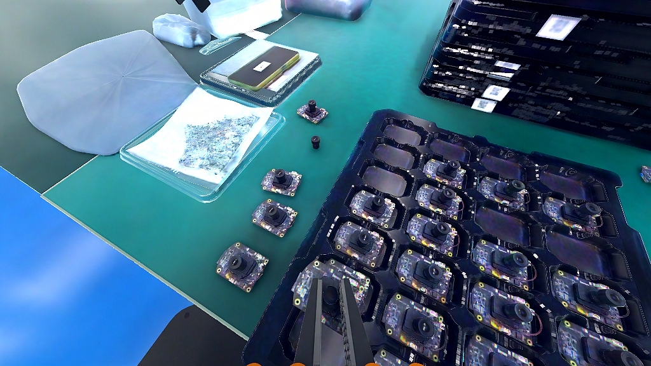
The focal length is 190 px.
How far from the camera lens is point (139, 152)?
0.30 m

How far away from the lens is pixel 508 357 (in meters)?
0.18

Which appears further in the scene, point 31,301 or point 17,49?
point 31,301

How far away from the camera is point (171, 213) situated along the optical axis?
0.868 ft

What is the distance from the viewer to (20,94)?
1.347 feet

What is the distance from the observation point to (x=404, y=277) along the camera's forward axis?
212 mm

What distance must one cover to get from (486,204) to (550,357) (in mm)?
155

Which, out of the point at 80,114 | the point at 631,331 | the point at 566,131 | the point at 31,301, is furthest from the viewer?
the point at 31,301

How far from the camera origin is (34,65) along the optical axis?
0.48m

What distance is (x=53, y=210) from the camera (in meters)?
1.11

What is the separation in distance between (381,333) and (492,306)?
0.12m

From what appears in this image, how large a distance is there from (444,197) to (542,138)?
260 millimetres

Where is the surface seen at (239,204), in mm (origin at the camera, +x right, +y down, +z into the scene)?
(-122, 31, 271)

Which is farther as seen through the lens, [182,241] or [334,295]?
[182,241]

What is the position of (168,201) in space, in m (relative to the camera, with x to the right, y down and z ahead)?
(-0.226, 0.027, 0.274)

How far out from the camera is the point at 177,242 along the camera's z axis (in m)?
0.24

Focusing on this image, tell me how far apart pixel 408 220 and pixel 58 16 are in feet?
4.16
